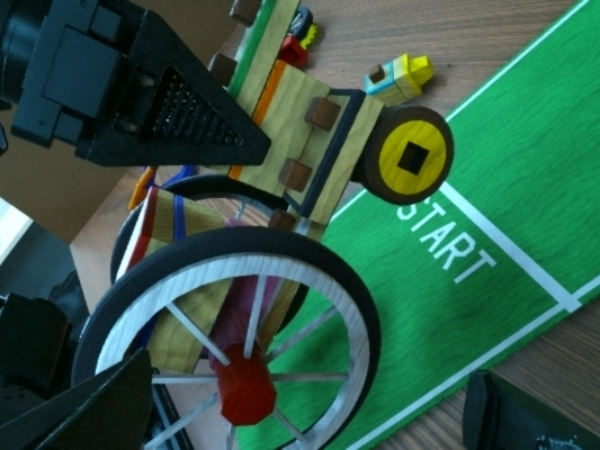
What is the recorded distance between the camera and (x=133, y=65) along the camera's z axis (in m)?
0.165

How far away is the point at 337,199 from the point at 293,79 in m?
0.065

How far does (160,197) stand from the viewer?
247mm

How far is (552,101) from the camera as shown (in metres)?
0.319

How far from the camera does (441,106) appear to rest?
0.397 meters

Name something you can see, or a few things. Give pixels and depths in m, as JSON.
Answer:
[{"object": "big wheel", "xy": [135, 288], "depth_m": 0.168}, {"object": "caster", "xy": [423, 171], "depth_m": 0.219}, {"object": "studded wooden block", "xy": [355, 114], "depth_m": 0.188}, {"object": "lamp", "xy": [412, 74], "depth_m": 0.409}]

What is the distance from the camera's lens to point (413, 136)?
0.211 m

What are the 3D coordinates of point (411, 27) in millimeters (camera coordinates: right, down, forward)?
(132, -234, 494)

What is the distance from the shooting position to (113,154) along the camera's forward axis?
0.175 metres

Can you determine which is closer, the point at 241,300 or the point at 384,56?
the point at 241,300

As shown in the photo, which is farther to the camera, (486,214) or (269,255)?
(486,214)

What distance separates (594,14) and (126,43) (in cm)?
36.1

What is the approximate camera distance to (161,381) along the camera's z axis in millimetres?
184

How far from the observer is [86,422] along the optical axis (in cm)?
6.2

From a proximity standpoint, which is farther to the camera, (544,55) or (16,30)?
(544,55)

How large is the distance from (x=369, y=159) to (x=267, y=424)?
0.780 feet

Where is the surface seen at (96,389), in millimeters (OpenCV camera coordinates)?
(-33, 27, 67)

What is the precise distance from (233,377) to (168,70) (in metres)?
0.141
